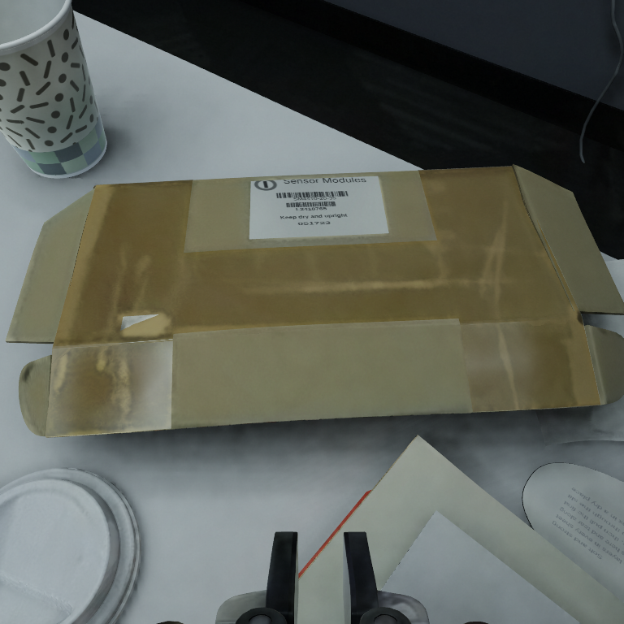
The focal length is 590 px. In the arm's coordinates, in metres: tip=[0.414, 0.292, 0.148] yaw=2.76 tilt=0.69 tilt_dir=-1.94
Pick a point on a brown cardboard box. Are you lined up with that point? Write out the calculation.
Brown cardboard box: at (402, 307)
Where the gripper would land, going straight down: (320, 586)
Offset right in the picture ≈ 0.041 m
Offset up in the picture ≈ 0.121 m
Picture right, in the arm's axes = (cos(yaw), sin(yaw)) = (cos(2.76), sin(2.76)) = (-0.928, 0.372)
Picture up, in the arm's axes = (-sin(yaw), cos(yaw)) = (-0.372, -0.928)
Move = offset right × picture right + offset up × picture up = 0.041 × (-0.928, 0.372) + 0.121 × (-0.372, -0.928) = (-0.083, -0.097) m
Goal = tip + move = (0.414, 0.292) + (-0.083, -0.097) = (0.331, 0.195) m
Distance to move = √((-0.083)² + (-0.097)²) = 0.128 m
Lined up (within 0.02 m)? 0.128 ≥ 0.02, so no
